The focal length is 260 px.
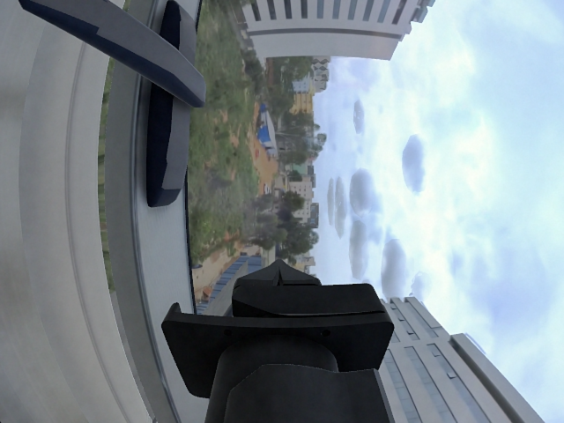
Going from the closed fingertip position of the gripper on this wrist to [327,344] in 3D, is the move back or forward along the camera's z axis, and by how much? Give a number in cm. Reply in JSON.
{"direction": "back", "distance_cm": 10.3}

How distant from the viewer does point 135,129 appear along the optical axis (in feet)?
0.48

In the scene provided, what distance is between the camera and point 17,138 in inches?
3.16

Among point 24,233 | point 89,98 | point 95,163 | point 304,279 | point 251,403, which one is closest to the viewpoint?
point 251,403

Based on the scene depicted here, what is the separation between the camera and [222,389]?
7.5cm

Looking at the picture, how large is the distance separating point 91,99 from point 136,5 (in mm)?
156

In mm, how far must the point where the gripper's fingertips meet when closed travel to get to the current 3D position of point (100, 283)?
253

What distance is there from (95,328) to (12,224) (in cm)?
23.4

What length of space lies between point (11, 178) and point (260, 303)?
15.0 centimetres

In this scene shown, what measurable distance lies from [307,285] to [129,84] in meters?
0.18

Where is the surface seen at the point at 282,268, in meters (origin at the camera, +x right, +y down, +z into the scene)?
(0.000, 0.035, 0.157)

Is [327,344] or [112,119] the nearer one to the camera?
[327,344]

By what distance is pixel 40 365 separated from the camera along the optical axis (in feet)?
0.27

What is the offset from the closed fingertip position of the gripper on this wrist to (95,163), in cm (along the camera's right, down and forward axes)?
(-24.0, -10.6, 6.5)

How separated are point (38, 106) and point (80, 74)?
82 mm

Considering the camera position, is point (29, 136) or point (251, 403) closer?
point (251, 403)

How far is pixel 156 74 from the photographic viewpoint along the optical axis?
11.4 centimetres

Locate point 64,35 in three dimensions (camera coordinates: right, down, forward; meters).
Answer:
(-0.234, -0.189, 0.155)

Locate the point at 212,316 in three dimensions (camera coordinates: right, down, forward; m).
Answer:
(-0.029, 0.044, 0.099)

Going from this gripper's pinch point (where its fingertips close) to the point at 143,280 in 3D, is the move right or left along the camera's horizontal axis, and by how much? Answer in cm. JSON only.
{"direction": "left", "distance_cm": 9.6}

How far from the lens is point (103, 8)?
0.06 meters

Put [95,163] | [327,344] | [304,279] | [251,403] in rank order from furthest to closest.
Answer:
[95,163] > [304,279] > [327,344] > [251,403]

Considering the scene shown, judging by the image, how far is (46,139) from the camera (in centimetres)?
16.9

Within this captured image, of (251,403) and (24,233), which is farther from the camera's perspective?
(24,233)

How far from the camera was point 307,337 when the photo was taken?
0.315ft

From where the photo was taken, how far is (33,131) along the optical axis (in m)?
0.15

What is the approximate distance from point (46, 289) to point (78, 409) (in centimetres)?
12.8
